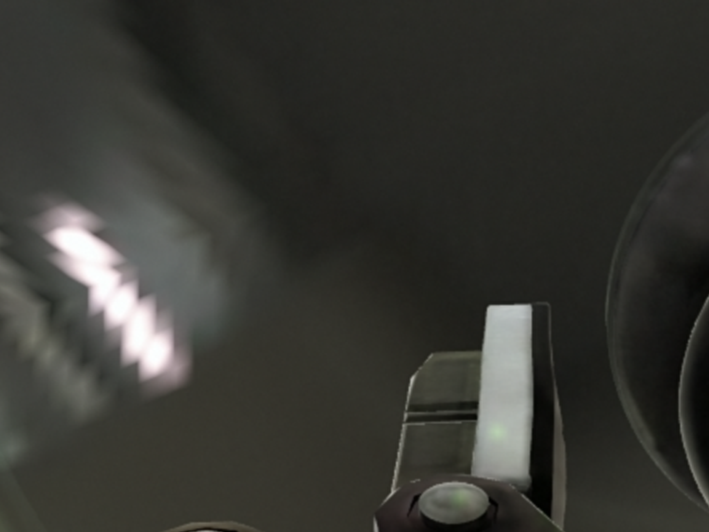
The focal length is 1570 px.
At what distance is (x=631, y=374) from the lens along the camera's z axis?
170 millimetres

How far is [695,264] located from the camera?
162 millimetres

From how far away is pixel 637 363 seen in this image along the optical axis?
0.169 m

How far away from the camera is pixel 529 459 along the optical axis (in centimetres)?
12.7
